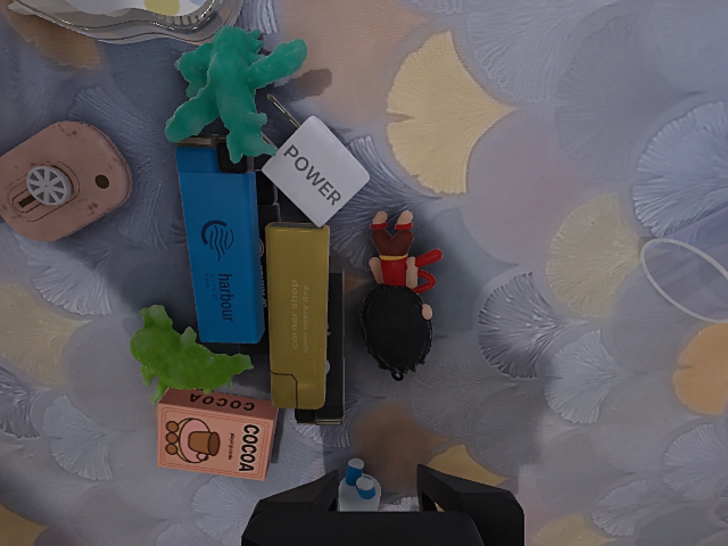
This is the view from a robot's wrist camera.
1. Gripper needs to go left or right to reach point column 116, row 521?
Left
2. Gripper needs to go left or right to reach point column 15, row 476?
Left
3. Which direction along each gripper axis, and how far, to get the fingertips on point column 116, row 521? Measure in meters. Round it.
0.15 meters left / 0.04 meters down / 0.02 meters forward
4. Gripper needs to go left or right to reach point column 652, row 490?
Right
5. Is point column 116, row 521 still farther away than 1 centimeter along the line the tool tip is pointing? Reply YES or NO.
YES
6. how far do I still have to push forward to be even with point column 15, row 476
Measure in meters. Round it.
0.01 meters
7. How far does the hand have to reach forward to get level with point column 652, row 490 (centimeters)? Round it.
2 centimeters
